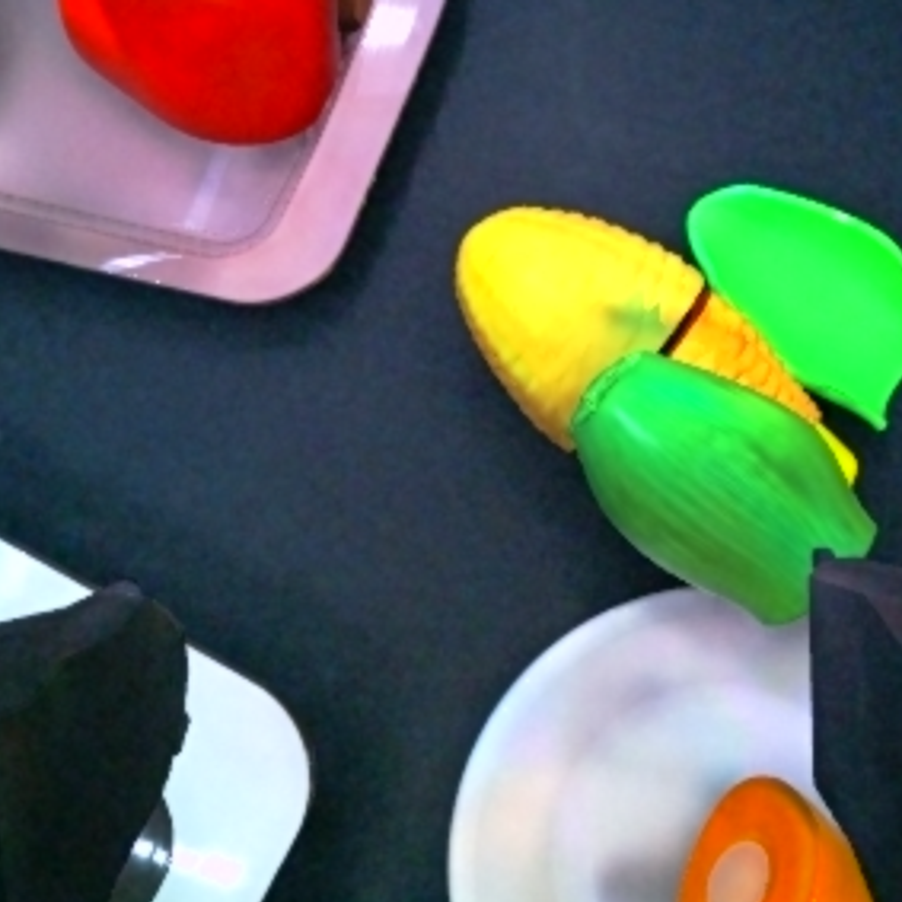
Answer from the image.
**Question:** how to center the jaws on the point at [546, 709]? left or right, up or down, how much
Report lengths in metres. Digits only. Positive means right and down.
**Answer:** 0.007, 0.084

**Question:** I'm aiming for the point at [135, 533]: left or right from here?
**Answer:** left

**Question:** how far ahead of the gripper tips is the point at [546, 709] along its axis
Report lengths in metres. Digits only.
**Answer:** 0.081

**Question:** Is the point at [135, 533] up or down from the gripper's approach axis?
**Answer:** down

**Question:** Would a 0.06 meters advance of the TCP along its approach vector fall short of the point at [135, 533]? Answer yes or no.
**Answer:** Yes

